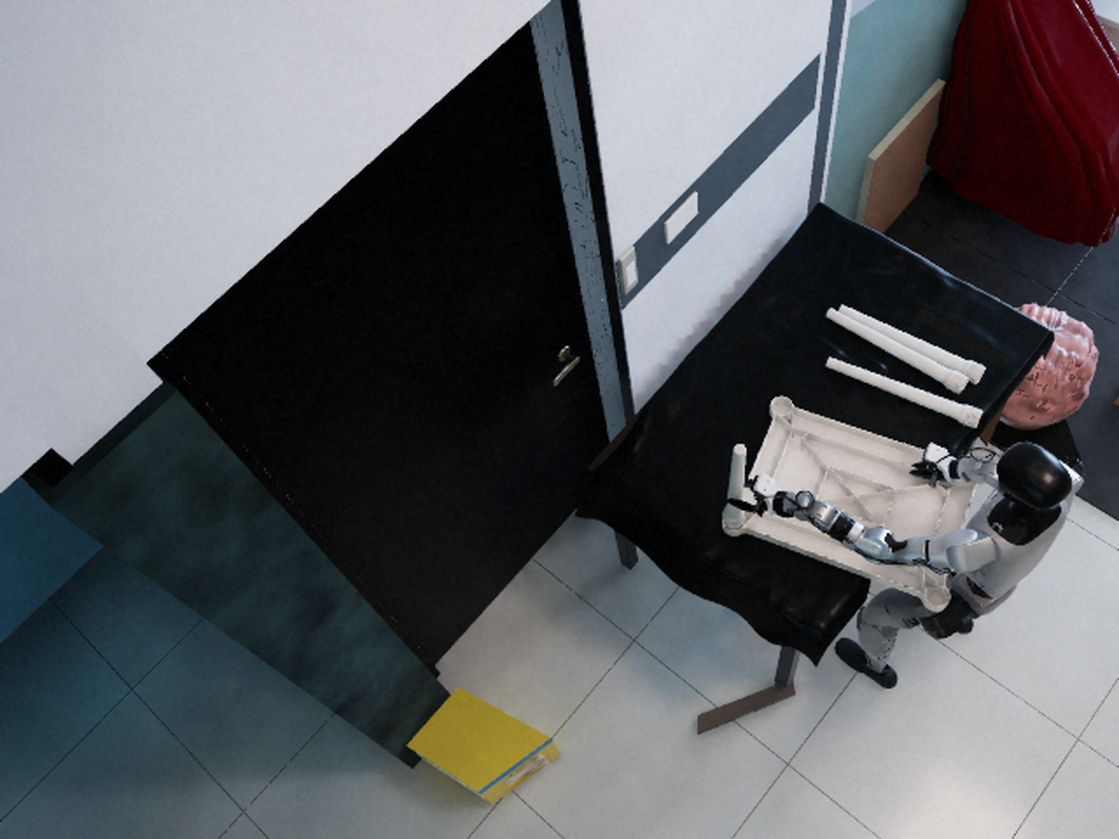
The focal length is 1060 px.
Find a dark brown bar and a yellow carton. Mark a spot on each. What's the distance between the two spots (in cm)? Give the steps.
Dark brown bar: pixel (707, 724), depth ≈ 319.3 cm
Yellow carton: pixel (495, 757), depth ≈ 301.3 cm
Difference in the image plane ≈ 62.8 cm
Depth difference = 319.3 - 301.3 = 18.0 cm
Distance = √(difference in the image plane² + depth difference²) = √(62.8² + 18.0²) = 65.3 cm
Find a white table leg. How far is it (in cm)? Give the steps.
Pixel: (962, 416)
Edges: (828, 359), (979, 419)
Size in the image = √((979 - 828)² + (419 - 359)²) = 162 px
Actual size ≈ 41.3 cm
Distance from the camera = focal length · actual size / size in the image = 1060 · 41.3 / 162 = 270.2 cm
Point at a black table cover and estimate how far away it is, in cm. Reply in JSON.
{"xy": [882, 277], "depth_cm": 301.6}
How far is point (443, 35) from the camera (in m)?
1.60
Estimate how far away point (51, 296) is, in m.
1.32
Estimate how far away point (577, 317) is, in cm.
280.9
